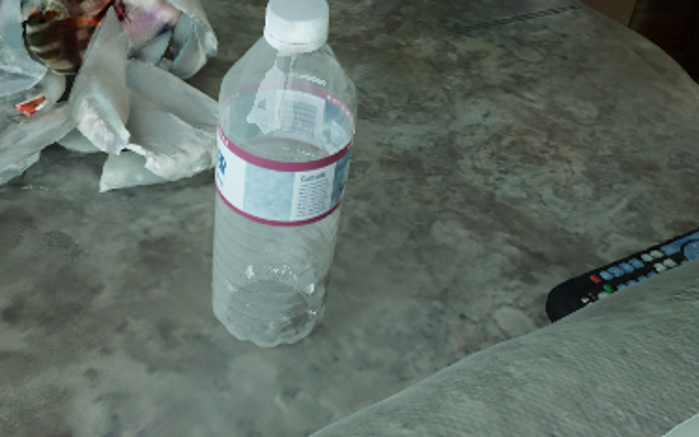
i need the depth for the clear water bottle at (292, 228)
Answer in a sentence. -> The estimated depth of the clear water bottle at (292, 228) from the camera is 46.7 cm.
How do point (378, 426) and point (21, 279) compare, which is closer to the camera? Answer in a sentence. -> For point (378, 426) versus point (21, 279), closer to the camera is point (378, 426).
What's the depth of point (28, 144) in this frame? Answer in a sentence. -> In this image, the depth of point (28, 144) is roughly 60.7 cm.
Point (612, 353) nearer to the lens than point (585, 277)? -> yes
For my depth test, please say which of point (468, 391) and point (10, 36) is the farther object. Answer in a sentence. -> Between point (468, 391) and point (10, 36), the object deeper in the scene is point (10, 36).
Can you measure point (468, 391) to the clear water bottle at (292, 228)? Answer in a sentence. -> From point (468, 391) to the clear water bottle at (292, 228) it is 14.6 cm.
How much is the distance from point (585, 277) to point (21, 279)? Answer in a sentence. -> The 3D distance between point (585, 277) and point (21, 279) comes to 32.1 cm.
